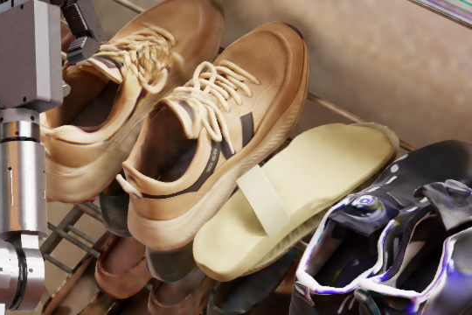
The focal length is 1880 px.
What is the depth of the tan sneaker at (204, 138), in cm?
207.8
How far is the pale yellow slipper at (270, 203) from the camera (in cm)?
202.5
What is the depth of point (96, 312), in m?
2.749
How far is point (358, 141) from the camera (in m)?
1.998
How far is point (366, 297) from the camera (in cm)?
182.1
